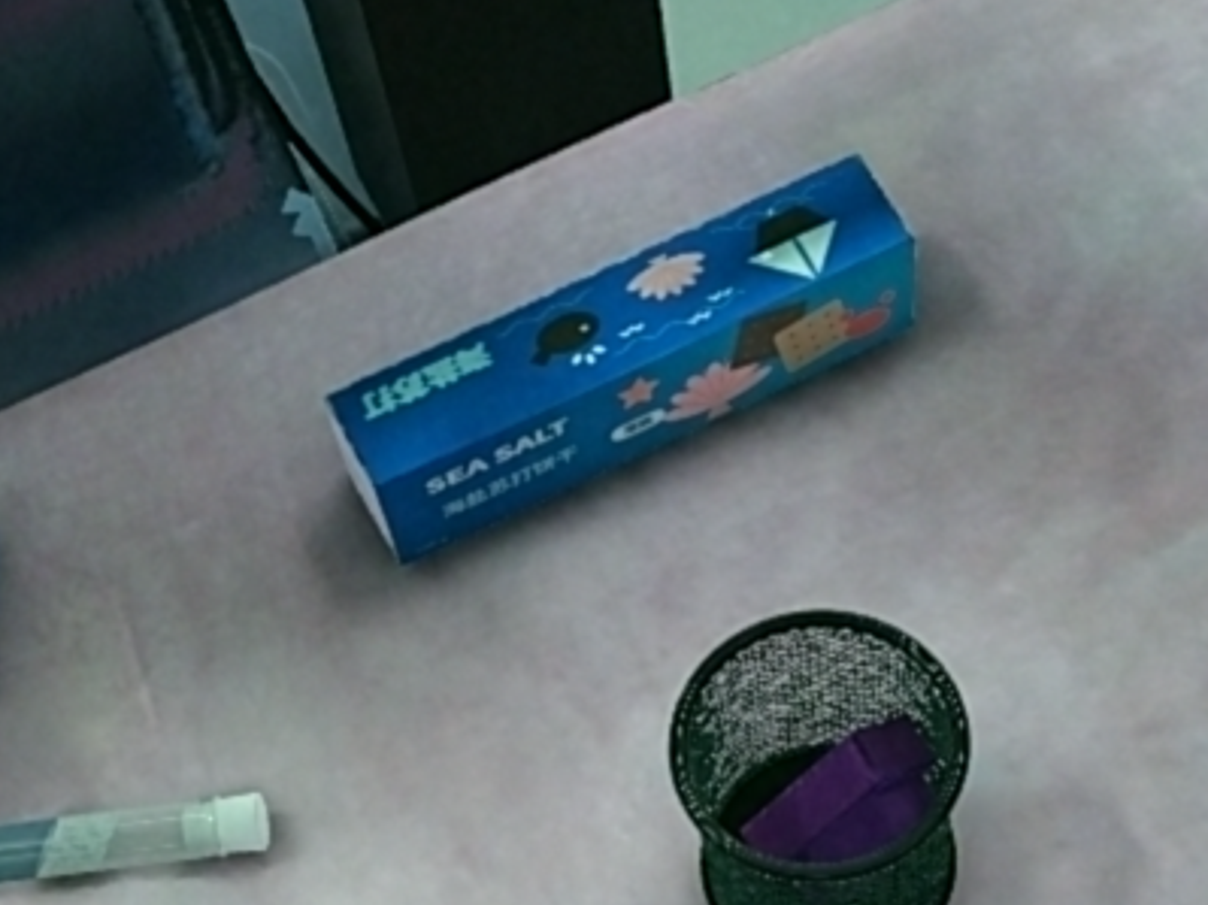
**Measure the width of the blue box from the image. In centimeters, please.**
approx. 7 centimeters

**How far does the blue box extend at its longest? In centimeters, please.**
approx. 21 centimeters

